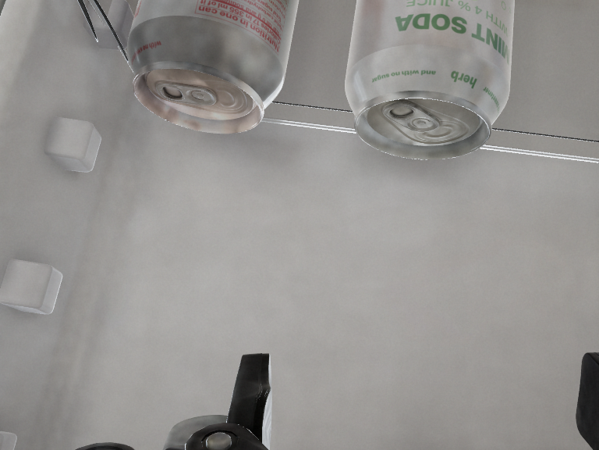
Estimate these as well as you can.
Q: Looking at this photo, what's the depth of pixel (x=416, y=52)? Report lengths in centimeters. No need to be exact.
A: 22
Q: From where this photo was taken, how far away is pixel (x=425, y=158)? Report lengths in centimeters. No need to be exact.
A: 27
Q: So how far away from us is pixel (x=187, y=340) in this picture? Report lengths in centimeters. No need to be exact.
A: 28
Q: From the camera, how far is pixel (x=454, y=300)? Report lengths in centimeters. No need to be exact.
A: 28
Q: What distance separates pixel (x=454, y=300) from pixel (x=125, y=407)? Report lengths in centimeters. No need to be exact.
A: 16
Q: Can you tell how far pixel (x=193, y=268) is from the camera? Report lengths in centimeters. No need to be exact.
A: 29
